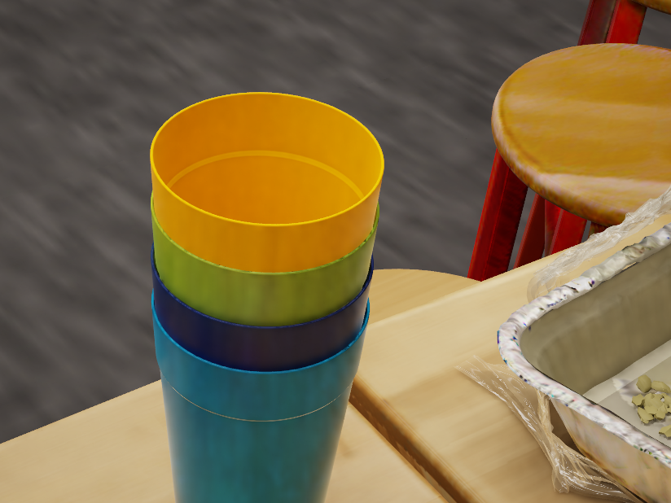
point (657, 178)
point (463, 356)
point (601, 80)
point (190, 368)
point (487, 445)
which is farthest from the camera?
point (601, 80)

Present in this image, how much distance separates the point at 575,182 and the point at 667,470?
679mm

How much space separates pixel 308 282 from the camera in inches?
25.03

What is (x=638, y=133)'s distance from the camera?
1.517 m

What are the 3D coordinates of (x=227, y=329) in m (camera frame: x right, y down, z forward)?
(-0.044, 0.031, 0.648)

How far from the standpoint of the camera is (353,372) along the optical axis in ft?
2.285

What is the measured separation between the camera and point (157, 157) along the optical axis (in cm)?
65.8

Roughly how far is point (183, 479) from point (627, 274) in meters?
0.298

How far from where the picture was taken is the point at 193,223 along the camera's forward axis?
0.624m

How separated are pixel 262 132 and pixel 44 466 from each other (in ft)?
0.777

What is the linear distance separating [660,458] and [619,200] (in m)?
0.688

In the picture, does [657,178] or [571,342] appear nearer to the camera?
[571,342]

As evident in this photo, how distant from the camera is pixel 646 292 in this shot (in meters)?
0.907

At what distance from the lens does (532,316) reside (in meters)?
0.854

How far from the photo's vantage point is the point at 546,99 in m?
1.551

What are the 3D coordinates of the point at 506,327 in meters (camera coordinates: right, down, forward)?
(0.090, 0.040, 0.842)

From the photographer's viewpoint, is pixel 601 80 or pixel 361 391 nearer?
pixel 361 391
